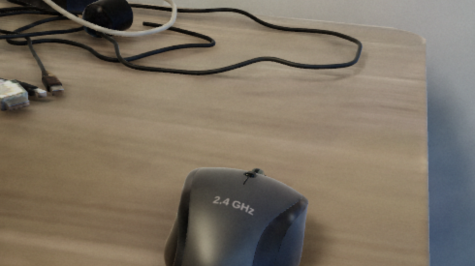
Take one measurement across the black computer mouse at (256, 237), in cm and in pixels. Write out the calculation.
Actual span ≈ 6.4 cm
Opposite edges: (171, 227), (303, 244)
Span in the image = √((303 − 171)² + (244 − 227)²) = 133 px
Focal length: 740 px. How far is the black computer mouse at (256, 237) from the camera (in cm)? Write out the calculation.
Distance from the camera = focal length × actual span ÷ span in the image = 740 × 6.4 ÷ 133 = 35.6 cm
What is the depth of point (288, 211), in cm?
35.9
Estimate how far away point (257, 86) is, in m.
0.61
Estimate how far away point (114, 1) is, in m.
0.72
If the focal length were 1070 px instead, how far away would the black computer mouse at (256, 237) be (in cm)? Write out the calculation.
Distance from the camera = focal length × actual span ÷ span in the image = 1070 × 6.4 ÷ 133 = 51.5 cm
